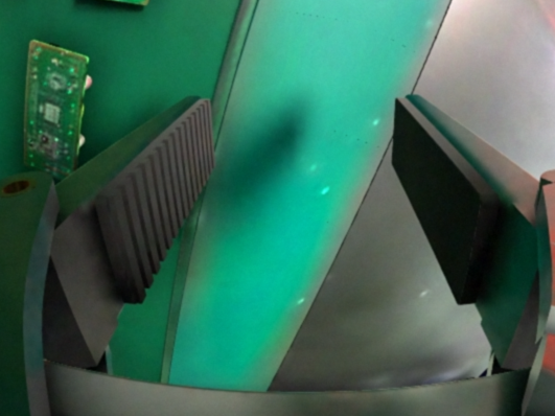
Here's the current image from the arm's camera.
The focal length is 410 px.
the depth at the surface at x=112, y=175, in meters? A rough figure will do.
Close to 0.06 m.

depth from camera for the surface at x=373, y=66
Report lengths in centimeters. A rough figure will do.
That's 17 cm.

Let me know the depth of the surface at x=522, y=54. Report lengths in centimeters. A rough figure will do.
I'd say 17 cm.

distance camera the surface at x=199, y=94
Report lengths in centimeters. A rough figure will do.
Estimated at 17 cm.

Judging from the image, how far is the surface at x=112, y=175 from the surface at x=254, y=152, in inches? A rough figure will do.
About 5 in.

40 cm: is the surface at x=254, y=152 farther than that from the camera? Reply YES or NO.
NO

